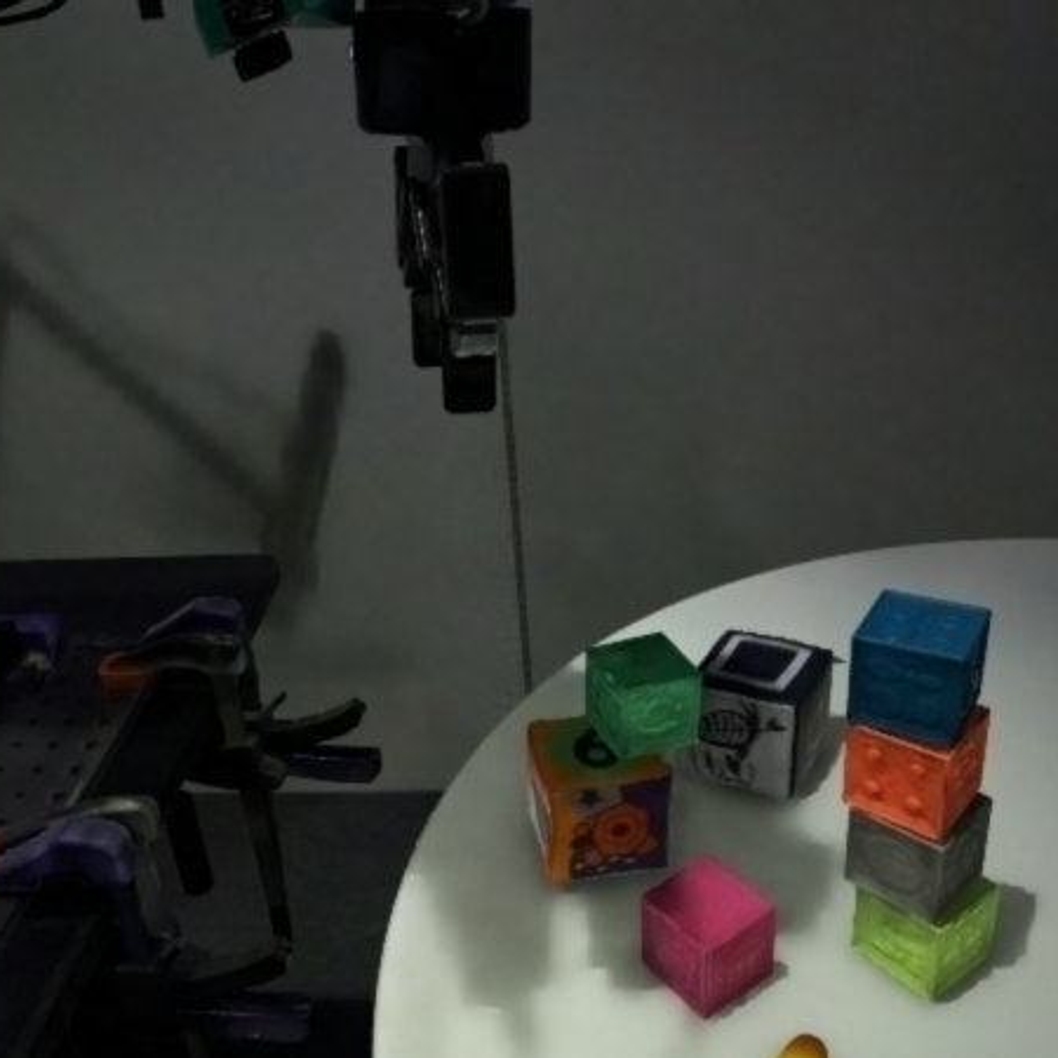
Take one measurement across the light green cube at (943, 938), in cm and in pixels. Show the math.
Real span ≈ 7.3 cm
Endpoints: (856, 947), (991, 934)
Apparent span = √((991 − 856)² + (947 − 934)²) = 136 px
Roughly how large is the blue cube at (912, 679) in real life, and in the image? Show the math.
Real span ≈ 7.3 cm
Endpoints: (902, 735), (928, 597)
Apparent span = √((928 − 902)² + (735 − 597)²) = 140 px
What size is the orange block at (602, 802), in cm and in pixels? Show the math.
Real span ≈ 8.9 cm
Endpoints: (595, 731), (609, 874)
Apparent span = √((609 − 595)² + (874 − 731)²) = 144 px
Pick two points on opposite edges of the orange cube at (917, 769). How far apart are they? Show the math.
Real span ≈ 7.6 cm
Endpoints: (844, 764), (982, 774)
Apparent span = √((982 − 844)² + (774 − 764)²) = 138 px
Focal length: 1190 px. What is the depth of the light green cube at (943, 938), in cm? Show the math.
Distance = focal length × real span ÷ apparent span = 1190 × 7.3 ÷ 136 = 63.9 cm
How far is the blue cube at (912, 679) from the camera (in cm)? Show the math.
Distance = focal length × real span ÷ apparent span = 1190 × 7.3 ÷ 140 = 62.0 cm
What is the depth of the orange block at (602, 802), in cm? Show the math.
Distance = focal length × real span ÷ apparent span = 1190 × 8.9 ÷ 144 = 73.5 cm
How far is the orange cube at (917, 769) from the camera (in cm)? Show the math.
Distance = focal length × real span ÷ apparent span = 1190 × 7.6 ÷ 138 = 65.5 cm
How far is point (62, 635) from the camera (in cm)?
87.7
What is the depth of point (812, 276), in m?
1.52
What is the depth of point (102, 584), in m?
0.99
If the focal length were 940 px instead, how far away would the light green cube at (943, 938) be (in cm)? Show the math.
Distance = focal length × real span ÷ apparent span = 940 × 7.3 ÷ 136 = 50.5 cm
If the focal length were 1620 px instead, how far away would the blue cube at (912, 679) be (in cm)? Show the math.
Distance = focal length × real span ÷ apparent span = 1620 × 7.3 ÷ 140 = 84.5 cm
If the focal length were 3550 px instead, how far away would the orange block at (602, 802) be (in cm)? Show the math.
Distance = focal length × real span ÷ apparent span = 3550 × 8.9 ÷ 144 = 219.4 cm
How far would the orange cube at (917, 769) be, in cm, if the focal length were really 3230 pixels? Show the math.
Distance = focal length × real span ÷ apparent span = 3230 × 7.6 ÷ 138 = 177.9 cm
